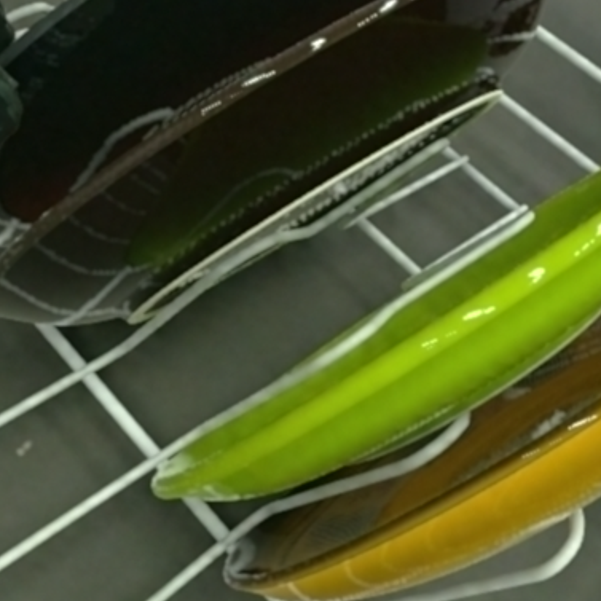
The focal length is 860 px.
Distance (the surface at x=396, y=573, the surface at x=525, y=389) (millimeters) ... 116
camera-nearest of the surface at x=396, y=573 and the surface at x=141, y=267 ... surface at x=396, y=573
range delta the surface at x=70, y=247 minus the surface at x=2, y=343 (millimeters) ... -98
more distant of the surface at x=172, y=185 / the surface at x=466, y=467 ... surface at x=466, y=467
